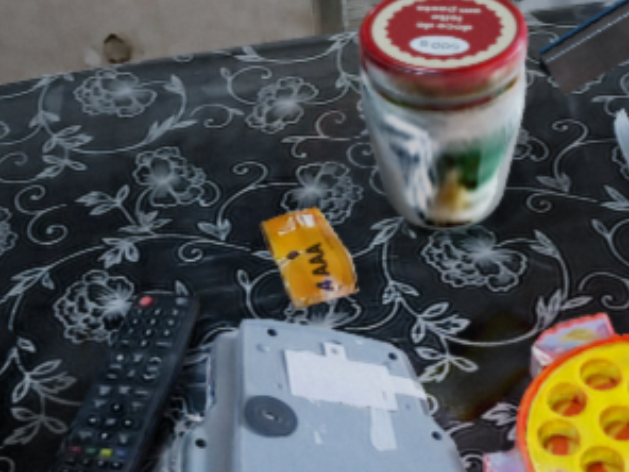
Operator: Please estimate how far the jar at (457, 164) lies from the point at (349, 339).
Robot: 14.3 cm
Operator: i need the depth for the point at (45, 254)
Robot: 74.3 cm
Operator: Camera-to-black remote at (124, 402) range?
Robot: 61.1 cm
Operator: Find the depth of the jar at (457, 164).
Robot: 67.3 cm
